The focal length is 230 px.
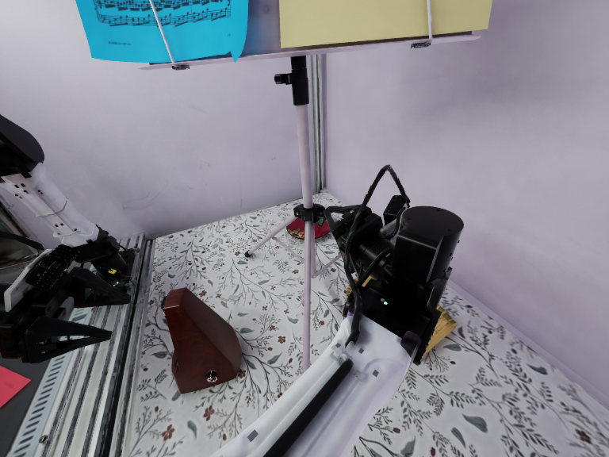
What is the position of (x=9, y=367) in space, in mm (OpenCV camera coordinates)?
(-605, 286, 480)

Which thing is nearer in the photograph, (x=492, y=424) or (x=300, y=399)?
(x=300, y=399)

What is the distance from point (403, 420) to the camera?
368 mm

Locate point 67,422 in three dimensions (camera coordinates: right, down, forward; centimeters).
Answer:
(-40.4, 33.0, 39.7)

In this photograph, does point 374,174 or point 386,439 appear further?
point 374,174

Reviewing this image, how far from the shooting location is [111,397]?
1.452ft

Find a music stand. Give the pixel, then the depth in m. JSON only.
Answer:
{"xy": [264, 21], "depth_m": 0.275}

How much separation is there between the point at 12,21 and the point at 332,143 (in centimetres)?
88.0

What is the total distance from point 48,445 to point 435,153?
900mm

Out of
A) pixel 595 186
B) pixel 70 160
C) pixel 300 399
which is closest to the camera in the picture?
pixel 300 399

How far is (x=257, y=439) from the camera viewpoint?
12.5 cm

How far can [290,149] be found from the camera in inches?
36.87

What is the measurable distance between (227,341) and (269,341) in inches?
3.59

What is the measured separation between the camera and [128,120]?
69.1 cm

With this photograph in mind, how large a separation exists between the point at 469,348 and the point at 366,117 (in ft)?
2.086

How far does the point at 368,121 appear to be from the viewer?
0.707 metres

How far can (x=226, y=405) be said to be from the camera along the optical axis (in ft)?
1.316

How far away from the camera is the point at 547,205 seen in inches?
14.94
